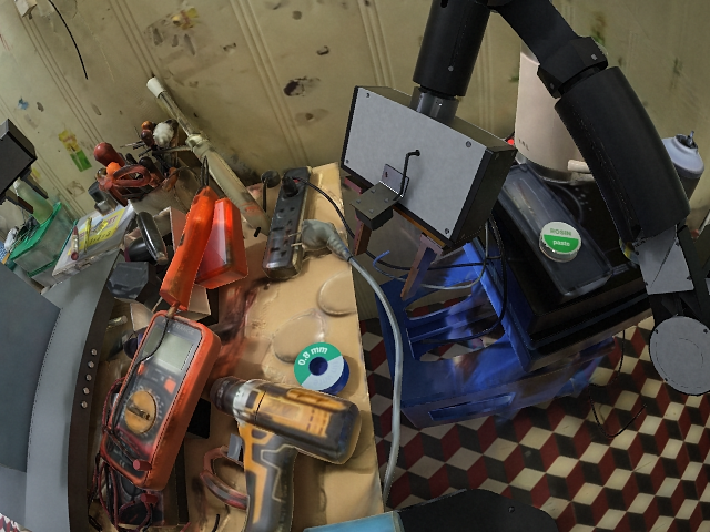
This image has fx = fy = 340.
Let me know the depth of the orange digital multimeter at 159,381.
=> 11.7 inches
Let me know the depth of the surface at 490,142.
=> 8.5 inches
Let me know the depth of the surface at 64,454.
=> 11.3 inches
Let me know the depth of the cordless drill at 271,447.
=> 11.3 inches
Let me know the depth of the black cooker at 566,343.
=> 17.2 inches
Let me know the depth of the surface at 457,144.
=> 8.6 inches
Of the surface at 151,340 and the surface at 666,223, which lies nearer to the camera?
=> the surface at 666,223
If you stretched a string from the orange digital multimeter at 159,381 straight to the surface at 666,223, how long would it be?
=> 17.6 inches
